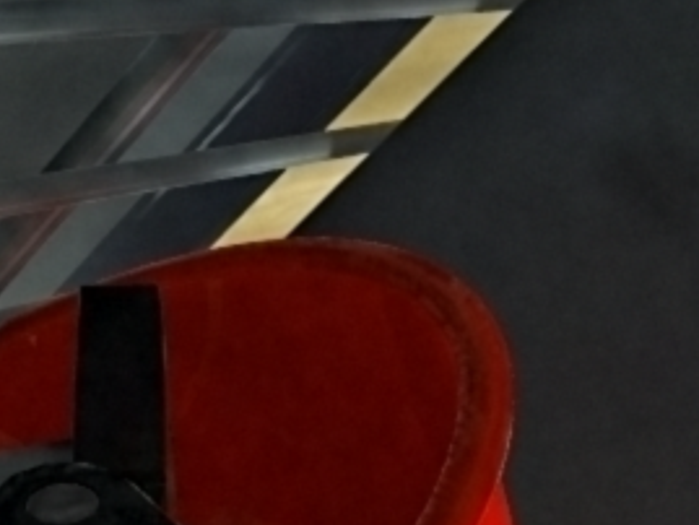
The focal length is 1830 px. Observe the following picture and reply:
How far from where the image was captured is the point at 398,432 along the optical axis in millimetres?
208

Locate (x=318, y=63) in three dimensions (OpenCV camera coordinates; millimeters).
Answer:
(-4, -27, 252)

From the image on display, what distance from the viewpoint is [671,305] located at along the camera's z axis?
8.55 inches

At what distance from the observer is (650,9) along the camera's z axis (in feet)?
0.703

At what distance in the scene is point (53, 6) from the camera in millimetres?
166

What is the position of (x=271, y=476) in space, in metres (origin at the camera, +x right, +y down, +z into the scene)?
(-0.010, 0.026, 0.224)

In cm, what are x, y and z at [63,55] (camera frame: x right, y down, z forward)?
(-3.4, -2.5, 21.7)

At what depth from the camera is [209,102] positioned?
25.2 centimetres

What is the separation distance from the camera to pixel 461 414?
164 millimetres

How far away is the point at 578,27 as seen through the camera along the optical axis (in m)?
0.220

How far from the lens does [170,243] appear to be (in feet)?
0.900

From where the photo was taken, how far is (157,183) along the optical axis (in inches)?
8.47
